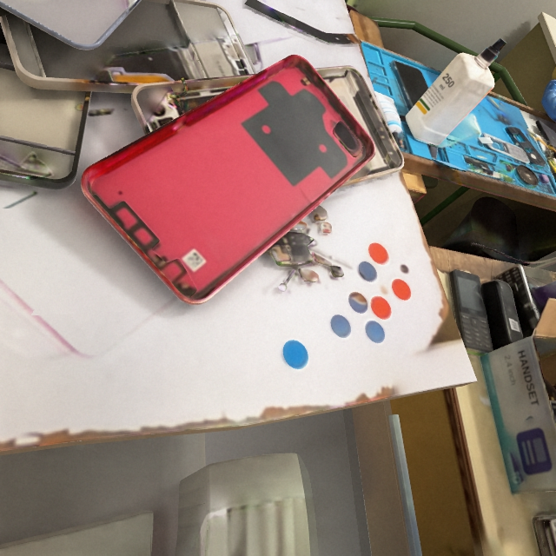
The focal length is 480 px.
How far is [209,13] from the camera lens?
29.3 cm

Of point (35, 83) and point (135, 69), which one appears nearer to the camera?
point (35, 83)

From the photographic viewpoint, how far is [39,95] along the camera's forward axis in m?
0.226

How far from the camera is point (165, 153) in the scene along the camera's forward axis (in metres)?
0.229

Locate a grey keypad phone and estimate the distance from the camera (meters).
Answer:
(472, 307), 0.726 meters

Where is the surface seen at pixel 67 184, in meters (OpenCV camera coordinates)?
(-0.093, -0.041, 0.211)

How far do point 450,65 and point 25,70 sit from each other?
2.636 ft

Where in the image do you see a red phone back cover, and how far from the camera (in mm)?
[191, 215], 225 mm

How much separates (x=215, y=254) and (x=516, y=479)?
0.593 m

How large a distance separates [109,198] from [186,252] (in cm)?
4.0

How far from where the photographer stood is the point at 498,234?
137.5cm

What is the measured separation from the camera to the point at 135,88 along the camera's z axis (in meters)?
0.234

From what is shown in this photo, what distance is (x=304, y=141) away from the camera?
10.71 inches

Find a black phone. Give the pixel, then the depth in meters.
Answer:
(501,317), 0.715 meters

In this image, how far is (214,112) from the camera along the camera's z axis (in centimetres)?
24.9

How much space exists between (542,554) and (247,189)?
0.631 meters

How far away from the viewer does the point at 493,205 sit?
4.595ft

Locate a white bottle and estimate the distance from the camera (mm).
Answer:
(458, 87), 825 mm

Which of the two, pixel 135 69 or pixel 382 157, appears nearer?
pixel 135 69

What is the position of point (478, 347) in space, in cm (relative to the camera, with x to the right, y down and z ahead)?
(29.2, 10.1, 69.6)

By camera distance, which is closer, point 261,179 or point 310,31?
point 261,179
